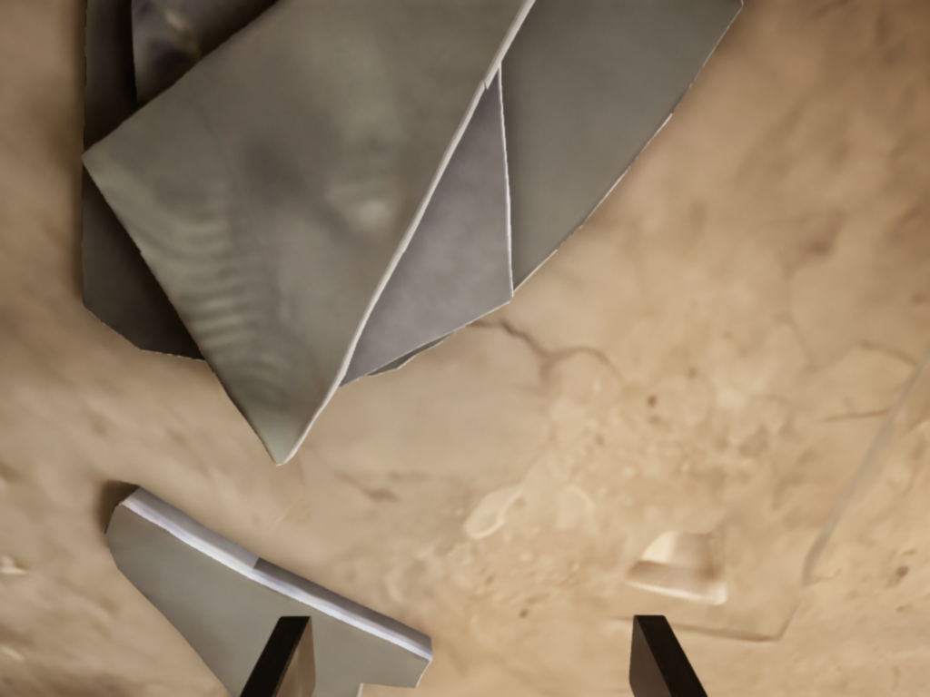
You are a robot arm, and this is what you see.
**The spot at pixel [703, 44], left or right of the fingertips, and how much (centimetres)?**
9.2 cm to the right.

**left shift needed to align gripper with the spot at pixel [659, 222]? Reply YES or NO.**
NO.

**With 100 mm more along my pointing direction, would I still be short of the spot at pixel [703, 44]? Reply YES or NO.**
NO.

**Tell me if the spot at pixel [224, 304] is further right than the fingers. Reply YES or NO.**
NO.

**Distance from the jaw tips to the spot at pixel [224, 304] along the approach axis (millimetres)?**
51 mm.

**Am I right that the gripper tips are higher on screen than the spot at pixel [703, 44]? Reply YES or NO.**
NO.

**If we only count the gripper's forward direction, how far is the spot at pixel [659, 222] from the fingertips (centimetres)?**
11.3 cm.

